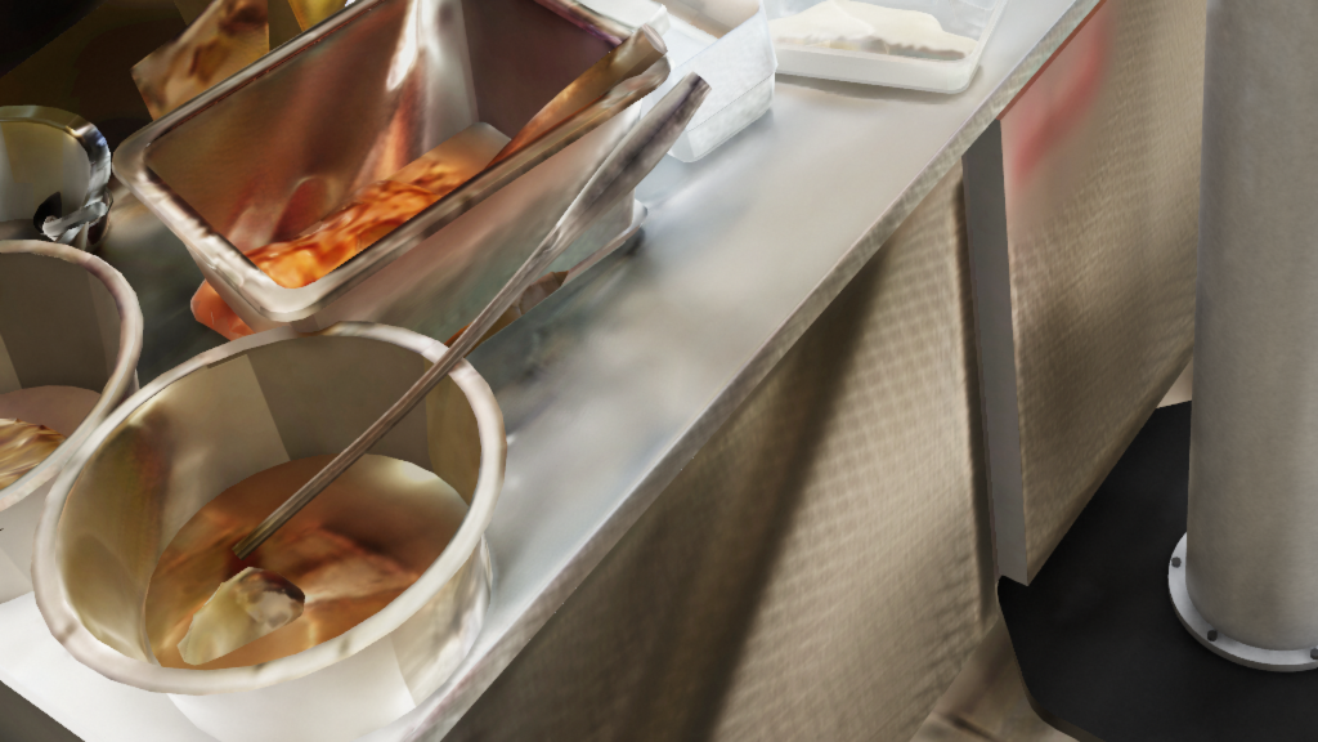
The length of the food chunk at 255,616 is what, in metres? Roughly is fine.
0.07 m
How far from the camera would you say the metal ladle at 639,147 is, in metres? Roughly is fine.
1.08 m
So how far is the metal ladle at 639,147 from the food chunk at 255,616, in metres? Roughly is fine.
0.36 m
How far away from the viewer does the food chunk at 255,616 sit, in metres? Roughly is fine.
1.07 m
